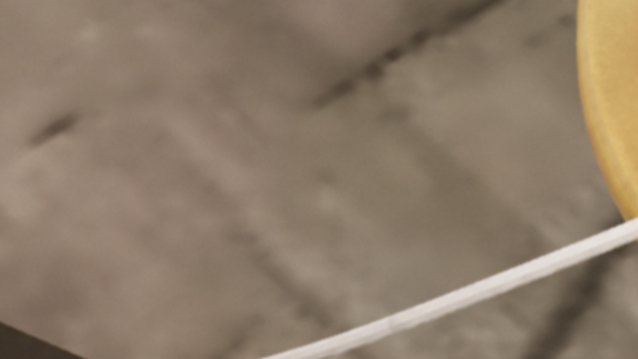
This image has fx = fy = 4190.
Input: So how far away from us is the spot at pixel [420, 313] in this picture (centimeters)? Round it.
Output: 91 cm.
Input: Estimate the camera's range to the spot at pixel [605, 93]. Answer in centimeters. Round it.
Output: 94 cm.
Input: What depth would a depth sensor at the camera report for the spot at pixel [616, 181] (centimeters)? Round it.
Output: 92 cm.
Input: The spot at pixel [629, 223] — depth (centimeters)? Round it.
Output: 90 cm.
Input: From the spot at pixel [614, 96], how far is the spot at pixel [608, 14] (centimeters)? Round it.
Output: 3 cm.
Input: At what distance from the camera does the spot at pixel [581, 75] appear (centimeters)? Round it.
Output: 94 cm.
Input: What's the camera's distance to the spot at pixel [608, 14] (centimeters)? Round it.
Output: 96 cm.
